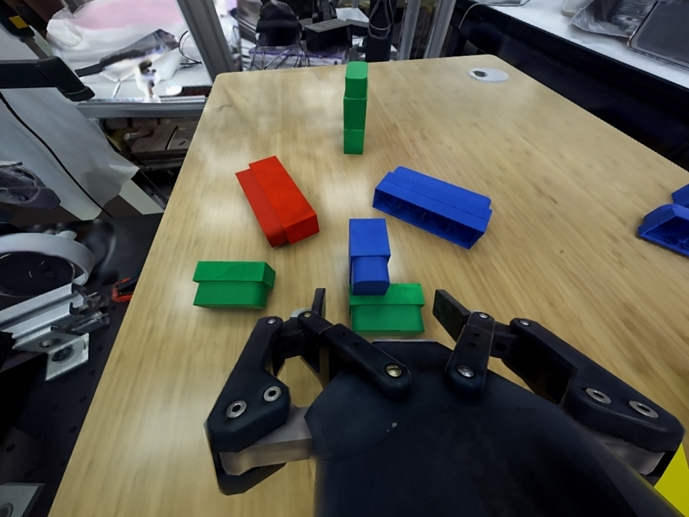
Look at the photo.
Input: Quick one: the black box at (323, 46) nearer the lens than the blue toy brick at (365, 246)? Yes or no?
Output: no
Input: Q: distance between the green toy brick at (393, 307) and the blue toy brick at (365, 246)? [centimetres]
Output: 5.7 cm
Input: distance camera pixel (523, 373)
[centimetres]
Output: 10.3 cm
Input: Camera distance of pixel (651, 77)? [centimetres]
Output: 39.0 cm
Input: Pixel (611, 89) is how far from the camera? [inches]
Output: 17.8 in
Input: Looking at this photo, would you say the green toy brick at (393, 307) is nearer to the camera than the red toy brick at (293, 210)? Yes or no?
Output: yes
